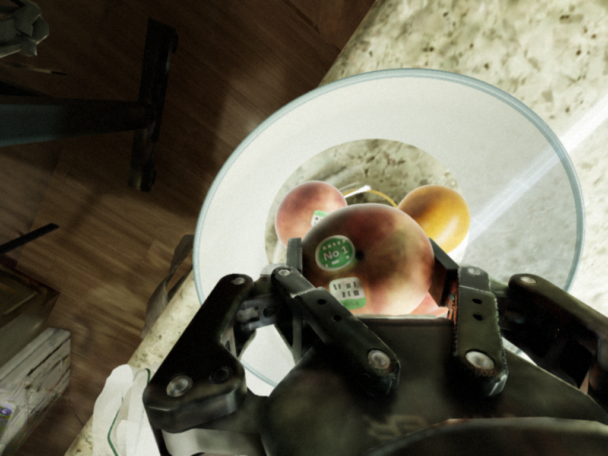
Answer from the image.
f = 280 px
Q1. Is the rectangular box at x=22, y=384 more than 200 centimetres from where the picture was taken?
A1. Nope

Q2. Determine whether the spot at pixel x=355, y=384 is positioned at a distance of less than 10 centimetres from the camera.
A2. Yep

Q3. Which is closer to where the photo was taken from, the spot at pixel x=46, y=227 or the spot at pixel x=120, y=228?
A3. spot at pixel x=46, y=227

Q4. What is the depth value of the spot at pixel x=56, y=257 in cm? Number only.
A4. 138.4

